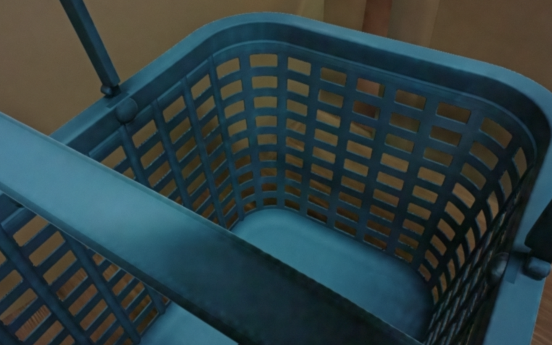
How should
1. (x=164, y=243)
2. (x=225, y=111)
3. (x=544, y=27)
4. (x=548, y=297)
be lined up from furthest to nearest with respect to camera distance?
(x=225, y=111), (x=548, y=297), (x=544, y=27), (x=164, y=243)

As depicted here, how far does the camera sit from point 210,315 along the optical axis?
38 millimetres

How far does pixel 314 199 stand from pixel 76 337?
13.54 inches

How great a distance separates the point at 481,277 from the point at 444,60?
16.4cm

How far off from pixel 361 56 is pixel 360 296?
25.1cm

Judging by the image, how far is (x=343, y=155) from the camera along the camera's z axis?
1.485 feet

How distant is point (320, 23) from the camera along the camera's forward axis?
1.303 feet

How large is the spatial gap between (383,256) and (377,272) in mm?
19

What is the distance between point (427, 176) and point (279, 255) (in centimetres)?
25.2

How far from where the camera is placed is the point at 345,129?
1.421ft

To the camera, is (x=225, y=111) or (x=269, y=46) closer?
(x=269, y=46)

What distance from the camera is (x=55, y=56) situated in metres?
0.399

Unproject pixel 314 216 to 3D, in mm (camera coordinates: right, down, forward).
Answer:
(49, 57, 598)

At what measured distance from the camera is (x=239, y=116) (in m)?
0.459

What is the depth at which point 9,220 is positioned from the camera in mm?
280

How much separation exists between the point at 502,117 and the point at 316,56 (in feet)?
0.515

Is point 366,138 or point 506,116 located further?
point 366,138

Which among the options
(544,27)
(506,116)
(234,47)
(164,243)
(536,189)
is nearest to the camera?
(164,243)

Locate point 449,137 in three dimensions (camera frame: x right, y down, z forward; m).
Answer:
(0.227, -0.046, 0.607)

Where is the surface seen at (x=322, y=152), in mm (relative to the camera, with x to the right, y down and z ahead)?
(69, -31, 681)

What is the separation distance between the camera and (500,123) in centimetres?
34.4

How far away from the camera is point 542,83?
1.590ft

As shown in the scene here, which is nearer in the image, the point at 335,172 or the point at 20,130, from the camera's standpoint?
the point at 20,130
